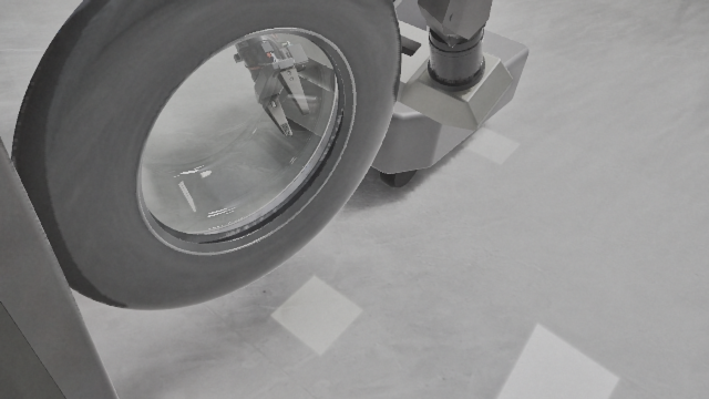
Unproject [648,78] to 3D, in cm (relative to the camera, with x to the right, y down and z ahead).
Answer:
(112.7, -46.5, 185.7)

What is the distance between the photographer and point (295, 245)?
2.312ft

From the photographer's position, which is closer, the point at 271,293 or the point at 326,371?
the point at 326,371

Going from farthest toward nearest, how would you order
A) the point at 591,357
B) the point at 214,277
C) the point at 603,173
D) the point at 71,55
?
the point at 603,173 → the point at 591,357 → the point at 214,277 → the point at 71,55

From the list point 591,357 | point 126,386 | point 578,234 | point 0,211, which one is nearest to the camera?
point 0,211

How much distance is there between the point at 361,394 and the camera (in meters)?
0.84

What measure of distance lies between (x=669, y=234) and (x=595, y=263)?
26.0 centimetres

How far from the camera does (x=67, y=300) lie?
1.235ft

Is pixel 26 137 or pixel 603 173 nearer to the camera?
pixel 26 137

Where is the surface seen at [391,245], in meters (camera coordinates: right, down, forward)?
(0.084, 0.104, 1.100)

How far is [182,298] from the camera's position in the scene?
1.943 ft

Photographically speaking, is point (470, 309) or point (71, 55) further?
point (470, 309)

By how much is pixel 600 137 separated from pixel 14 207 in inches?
61.81

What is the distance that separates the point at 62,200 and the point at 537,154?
1284mm

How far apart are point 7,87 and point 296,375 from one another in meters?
1.25

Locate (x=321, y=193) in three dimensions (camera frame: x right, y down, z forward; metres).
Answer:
(-0.046, -0.009, 0.683)

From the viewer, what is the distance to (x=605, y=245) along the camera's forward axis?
116.4 cm

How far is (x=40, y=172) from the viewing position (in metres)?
0.38

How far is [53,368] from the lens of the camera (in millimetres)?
400

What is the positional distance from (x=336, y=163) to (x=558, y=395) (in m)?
0.60

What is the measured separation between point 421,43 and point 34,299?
71.2cm

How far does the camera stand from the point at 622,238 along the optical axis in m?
1.19

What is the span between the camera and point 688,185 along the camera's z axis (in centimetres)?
137.3
